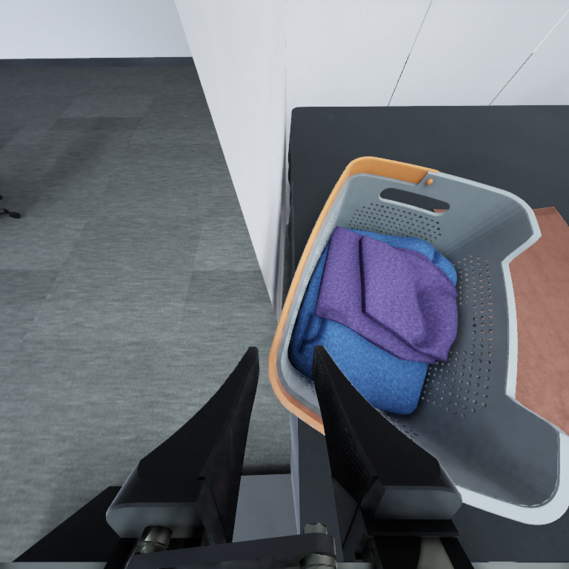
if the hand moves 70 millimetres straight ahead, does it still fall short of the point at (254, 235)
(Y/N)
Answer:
Y
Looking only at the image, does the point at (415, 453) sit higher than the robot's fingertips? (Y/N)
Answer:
N
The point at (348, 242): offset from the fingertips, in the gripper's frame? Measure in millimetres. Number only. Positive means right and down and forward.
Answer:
132, -40, 268
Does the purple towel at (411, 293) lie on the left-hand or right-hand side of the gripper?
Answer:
right
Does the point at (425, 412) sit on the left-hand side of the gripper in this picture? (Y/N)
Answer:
N
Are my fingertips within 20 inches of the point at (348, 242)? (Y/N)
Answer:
Y
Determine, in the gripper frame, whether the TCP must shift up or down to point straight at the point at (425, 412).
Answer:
down
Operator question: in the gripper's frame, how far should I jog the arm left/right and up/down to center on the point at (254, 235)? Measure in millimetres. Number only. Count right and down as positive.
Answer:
-34, -70
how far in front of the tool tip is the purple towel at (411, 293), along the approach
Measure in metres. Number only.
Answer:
0.175
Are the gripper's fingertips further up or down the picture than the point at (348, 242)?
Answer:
down
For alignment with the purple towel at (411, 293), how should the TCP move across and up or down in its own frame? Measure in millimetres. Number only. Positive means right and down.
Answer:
218, 33
